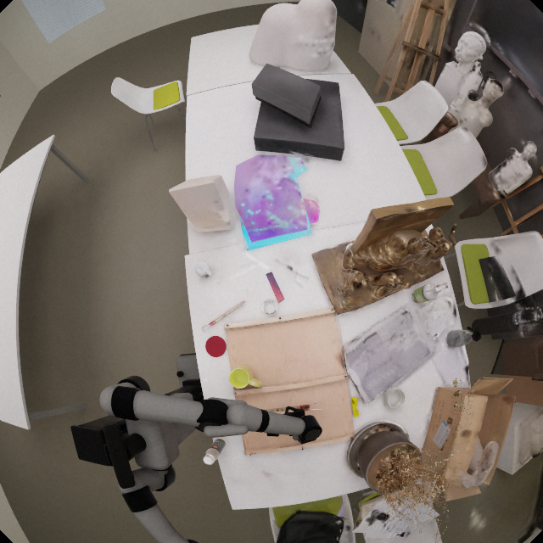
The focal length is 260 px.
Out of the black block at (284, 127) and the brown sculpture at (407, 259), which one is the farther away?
the black block
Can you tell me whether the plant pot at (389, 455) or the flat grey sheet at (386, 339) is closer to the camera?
the plant pot
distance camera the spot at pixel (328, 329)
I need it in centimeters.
around 100.4 cm
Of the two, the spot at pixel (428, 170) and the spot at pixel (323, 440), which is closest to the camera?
the spot at pixel (323, 440)
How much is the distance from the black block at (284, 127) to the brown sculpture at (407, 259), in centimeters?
around 86.8 cm
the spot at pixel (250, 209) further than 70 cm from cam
yes
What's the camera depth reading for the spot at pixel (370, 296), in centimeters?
around 100.7 cm
